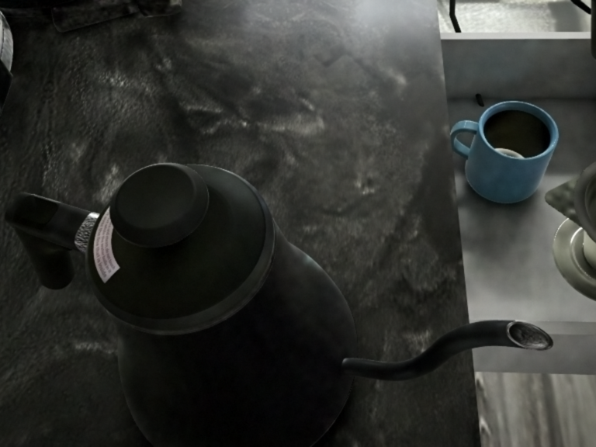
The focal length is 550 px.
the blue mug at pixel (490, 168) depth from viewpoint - 22.3 inches.
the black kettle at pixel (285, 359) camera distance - 10.7 inches.
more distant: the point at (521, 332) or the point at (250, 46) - The point at (250, 46).
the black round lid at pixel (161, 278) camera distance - 8.7 inches.
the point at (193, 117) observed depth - 19.5 inches.
